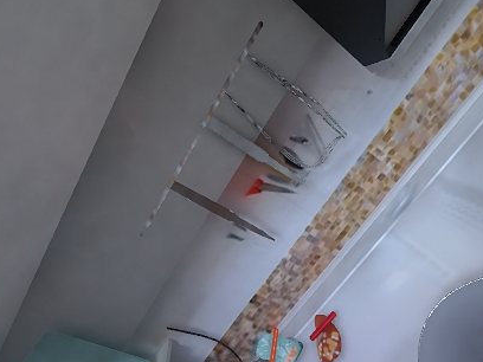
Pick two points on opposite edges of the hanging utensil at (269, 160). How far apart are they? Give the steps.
Physical size ≈ 27.8 cm
Edges: (208, 120), (306, 185)
Size in pixels = √((306 − 208)² + (185 − 120)²) = 118 px
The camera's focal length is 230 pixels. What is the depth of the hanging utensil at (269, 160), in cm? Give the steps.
Distance from the camera = focal length × physical size ÷ size in pixels = 230 × 27.8 ÷ 118 = 54.2 cm
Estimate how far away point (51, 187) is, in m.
0.42
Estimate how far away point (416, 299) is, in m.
0.51
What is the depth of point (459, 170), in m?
0.56
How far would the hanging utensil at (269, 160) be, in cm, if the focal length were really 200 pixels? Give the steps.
Distance from the camera = focal length × physical size ÷ size in pixels = 200 × 27.8 ÷ 118 = 47.1 cm
